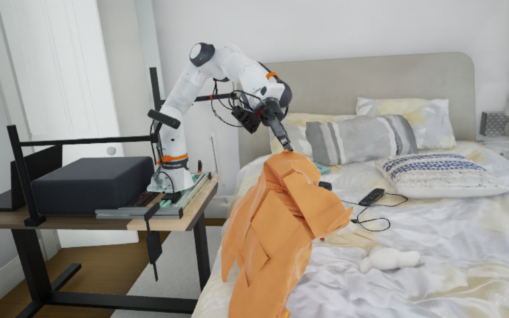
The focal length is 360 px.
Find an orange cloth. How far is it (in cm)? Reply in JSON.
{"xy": [277, 243], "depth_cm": 89.2}
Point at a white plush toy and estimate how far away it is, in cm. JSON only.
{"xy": [389, 258], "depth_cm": 113.0}
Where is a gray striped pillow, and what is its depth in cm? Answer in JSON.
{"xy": [355, 147], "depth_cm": 219.1}
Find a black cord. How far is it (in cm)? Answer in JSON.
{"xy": [354, 221], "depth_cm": 146.7}
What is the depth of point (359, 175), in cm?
202.0
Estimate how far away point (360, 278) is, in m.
1.082
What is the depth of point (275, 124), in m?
1.063
